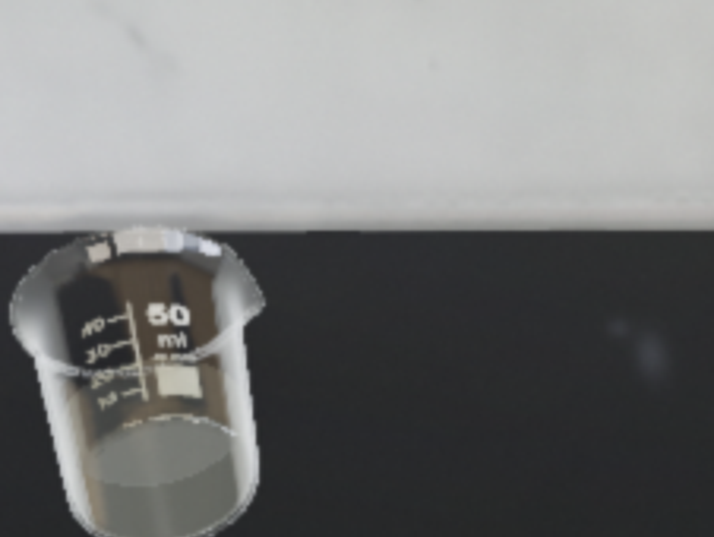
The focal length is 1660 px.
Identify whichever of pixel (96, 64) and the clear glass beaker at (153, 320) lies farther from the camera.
pixel (96, 64)
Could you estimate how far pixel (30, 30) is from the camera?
47.5 centimeters
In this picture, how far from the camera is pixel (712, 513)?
39.4 centimeters
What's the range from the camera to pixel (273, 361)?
44.5 centimeters
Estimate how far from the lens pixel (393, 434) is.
42.1 centimeters
